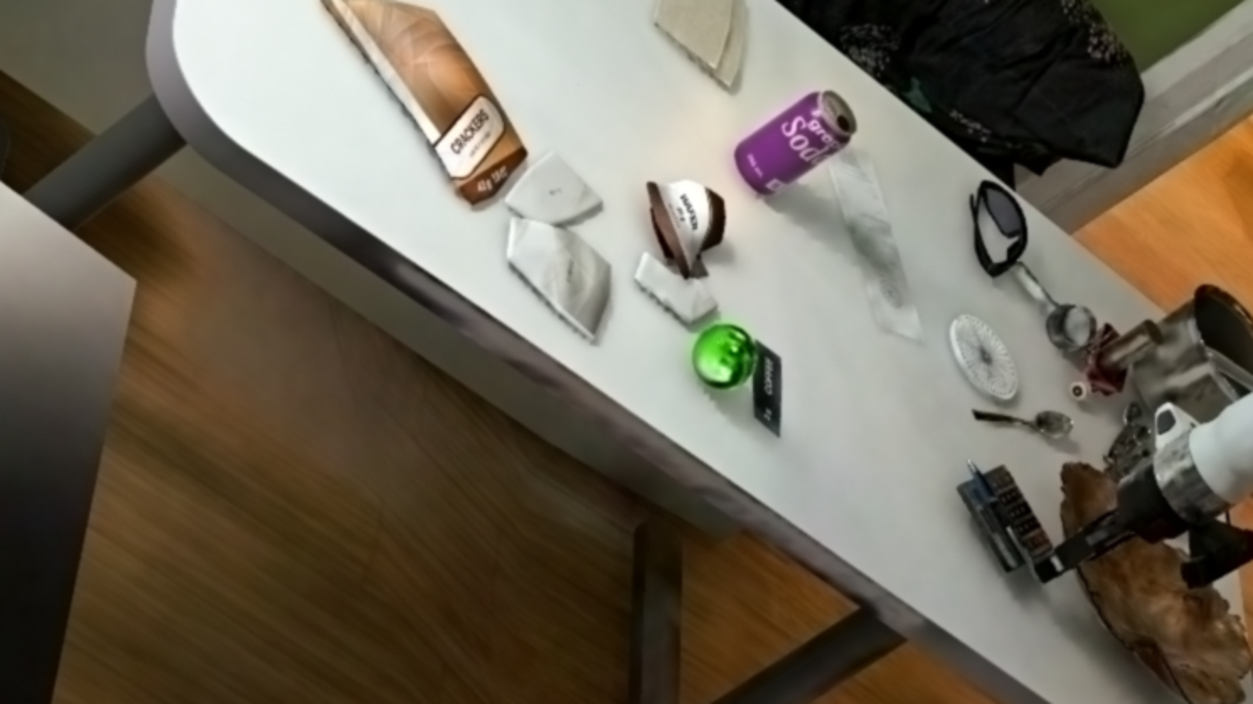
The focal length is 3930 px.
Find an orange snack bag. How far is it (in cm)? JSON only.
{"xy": [396, 42], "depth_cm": 365.1}
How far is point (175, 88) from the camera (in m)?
3.39
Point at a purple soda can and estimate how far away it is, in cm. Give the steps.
Location: (763, 172)
Opposite edges: (742, 178), (848, 105)
Apparent size = √((848 - 742)² + (178 - 105)²) = 129 px
Physical size ≈ 13.2 cm
Depth = focal length · physical size / apparent size = 3930 · 13.2 / 129 = 402.1 cm
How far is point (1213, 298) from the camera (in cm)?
454.8
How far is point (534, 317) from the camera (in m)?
3.60
